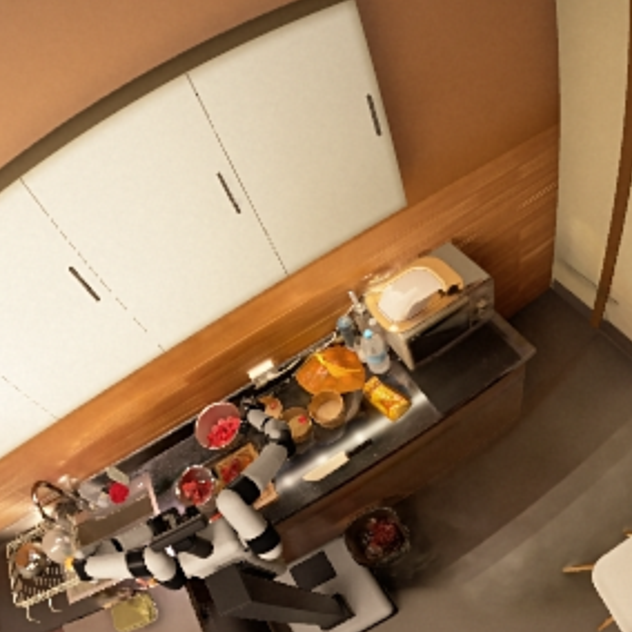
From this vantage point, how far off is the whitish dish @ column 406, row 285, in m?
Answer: 1.85 m.
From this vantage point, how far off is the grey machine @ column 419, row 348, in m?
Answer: 1.79 m.
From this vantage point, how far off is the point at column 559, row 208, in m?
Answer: 2.26 m.
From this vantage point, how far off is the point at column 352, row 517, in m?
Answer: 2.11 m.
